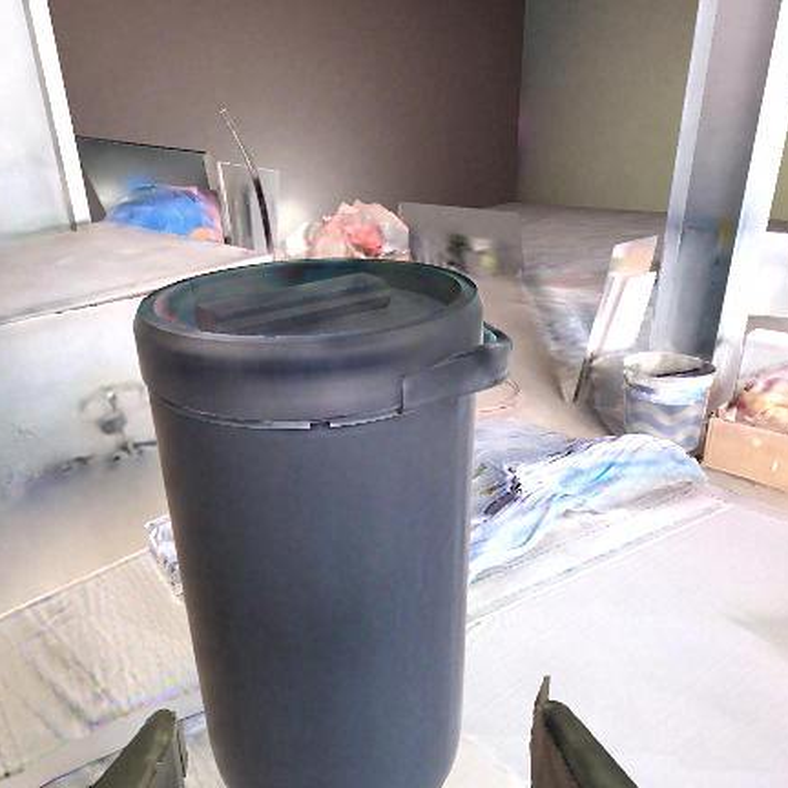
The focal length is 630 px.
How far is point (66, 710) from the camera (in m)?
0.373
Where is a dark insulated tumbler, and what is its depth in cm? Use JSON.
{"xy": [338, 630], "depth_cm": 16.4}
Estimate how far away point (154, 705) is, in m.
0.373
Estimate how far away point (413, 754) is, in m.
0.192
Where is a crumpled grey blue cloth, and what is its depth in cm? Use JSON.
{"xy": [551, 473], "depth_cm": 59.4}
